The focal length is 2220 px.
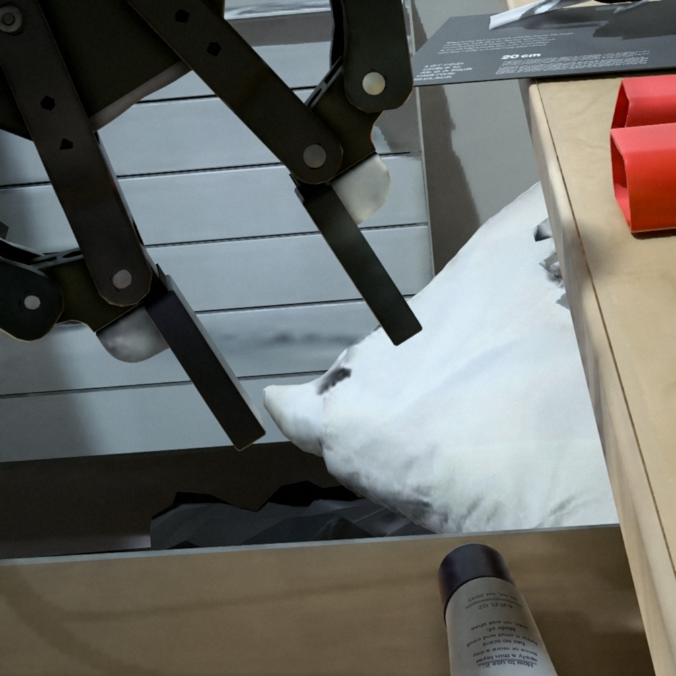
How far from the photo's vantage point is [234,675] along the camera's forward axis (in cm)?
48.6

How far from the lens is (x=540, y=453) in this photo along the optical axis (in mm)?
1789

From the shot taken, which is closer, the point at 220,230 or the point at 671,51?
the point at 671,51

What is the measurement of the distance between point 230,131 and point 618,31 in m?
1.50

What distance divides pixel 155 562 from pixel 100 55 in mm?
156

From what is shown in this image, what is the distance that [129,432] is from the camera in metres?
2.41

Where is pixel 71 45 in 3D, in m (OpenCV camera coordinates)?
(-0.054, -0.059, 0.447)

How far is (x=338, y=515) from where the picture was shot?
7.635 feet

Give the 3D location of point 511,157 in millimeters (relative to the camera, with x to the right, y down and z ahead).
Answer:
(186, -193, 2379)

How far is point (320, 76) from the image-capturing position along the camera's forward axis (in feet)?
7.50

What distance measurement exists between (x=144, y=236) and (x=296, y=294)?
0.562 feet

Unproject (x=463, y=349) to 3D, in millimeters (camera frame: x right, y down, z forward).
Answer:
(108, 10, 1905)

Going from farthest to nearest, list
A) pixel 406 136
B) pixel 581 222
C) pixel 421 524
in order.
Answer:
pixel 406 136, pixel 421 524, pixel 581 222

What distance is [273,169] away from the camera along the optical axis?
231.6 centimetres

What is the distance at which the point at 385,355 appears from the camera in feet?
6.41

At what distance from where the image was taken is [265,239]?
2.34 m

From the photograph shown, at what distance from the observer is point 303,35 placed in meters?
2.27

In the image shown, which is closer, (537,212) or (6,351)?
(537,212)

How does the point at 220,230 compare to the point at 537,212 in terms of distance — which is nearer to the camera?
the point at 537,212

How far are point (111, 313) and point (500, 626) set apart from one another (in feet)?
0.34

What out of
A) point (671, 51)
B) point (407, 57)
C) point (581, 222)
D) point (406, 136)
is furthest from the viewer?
point (406, 136)

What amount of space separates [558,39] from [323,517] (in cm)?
155.6

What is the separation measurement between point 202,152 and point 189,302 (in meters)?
0.16
